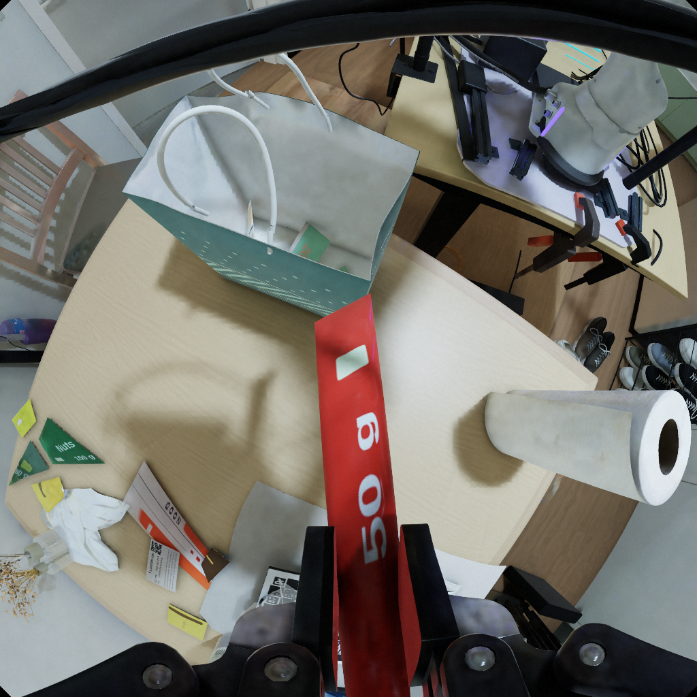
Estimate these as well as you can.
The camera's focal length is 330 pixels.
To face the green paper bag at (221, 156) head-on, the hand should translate 148 mm left and 238 mm up.
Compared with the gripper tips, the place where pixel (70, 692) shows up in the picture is lower.
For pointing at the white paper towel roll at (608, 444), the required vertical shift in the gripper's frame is down.
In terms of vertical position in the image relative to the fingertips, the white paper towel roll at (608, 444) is further up.
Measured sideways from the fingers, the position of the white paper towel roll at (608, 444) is 208 mm right.
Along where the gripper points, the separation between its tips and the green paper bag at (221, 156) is 269 mm.
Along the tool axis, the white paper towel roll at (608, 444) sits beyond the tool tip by 126 mm.
